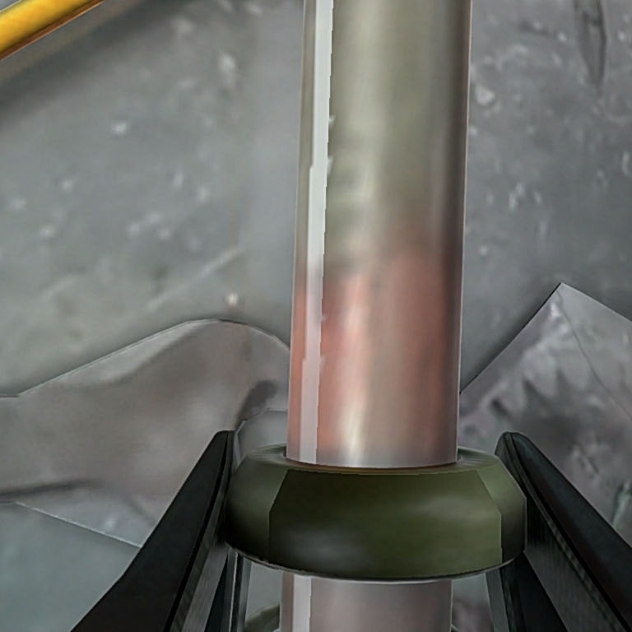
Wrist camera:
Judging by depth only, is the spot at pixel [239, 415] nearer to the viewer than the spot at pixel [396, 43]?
no

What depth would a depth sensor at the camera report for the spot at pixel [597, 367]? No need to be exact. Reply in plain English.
20 centimeters or so.

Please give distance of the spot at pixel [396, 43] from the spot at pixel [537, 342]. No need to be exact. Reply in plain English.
That's roughly 14 centimeters.

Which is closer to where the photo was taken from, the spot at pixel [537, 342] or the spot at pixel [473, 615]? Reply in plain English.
Should be the spot at pixel [473, 615].

